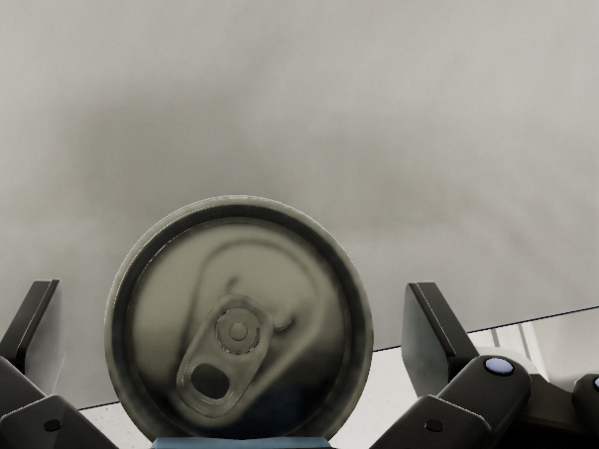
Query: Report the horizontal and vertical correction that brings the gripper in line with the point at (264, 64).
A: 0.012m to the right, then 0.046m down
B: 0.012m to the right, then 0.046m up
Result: B: 0.012m to the right, then 0.046m up
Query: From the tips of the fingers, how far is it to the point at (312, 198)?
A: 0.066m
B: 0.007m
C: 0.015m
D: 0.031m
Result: A: 0.066m
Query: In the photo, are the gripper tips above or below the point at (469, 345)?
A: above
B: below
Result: A: above
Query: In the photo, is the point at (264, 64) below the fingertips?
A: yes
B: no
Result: B: no
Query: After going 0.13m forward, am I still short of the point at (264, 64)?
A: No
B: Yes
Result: A: No
